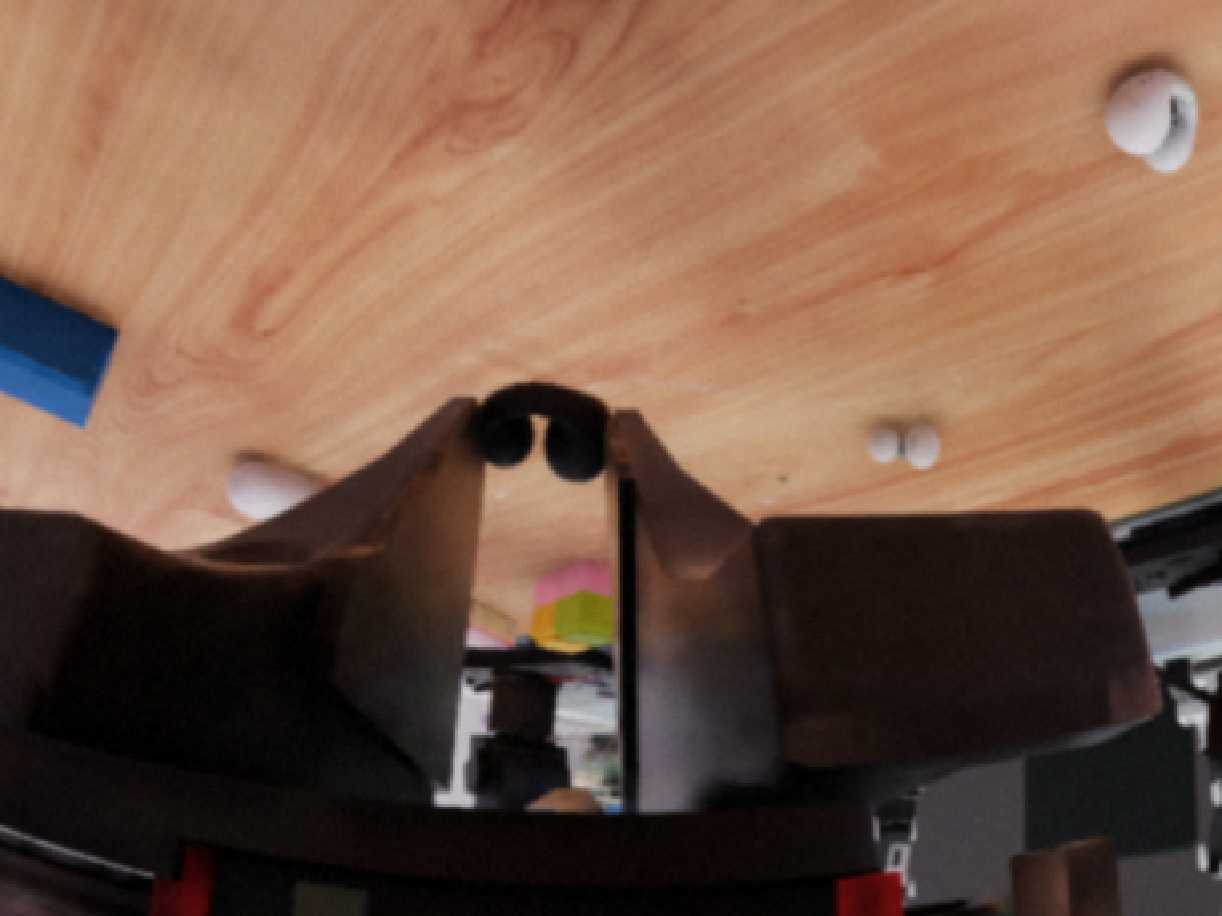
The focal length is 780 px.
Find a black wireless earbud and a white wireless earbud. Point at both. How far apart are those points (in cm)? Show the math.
Black wireless earbud: pixel (507, 440), depth ~ 14.4 cm
White wireless earbud: pixel (1124, 115), depth ~ 13.3 cm
Offset in the image plane ~ 14.8 cm
Depth offset = 14.4 - 13.3 = 1.1 cm
Distance = sqrt(offset in the image plane**2 + depth offset**2) = sqrt(14.8**2 + 1.1**2) = 14.8 cm
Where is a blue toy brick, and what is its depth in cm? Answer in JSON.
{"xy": [57, 336], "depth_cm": 25.3}
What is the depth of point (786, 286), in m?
0.22
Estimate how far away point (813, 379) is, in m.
0.26
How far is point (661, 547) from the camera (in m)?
0.08
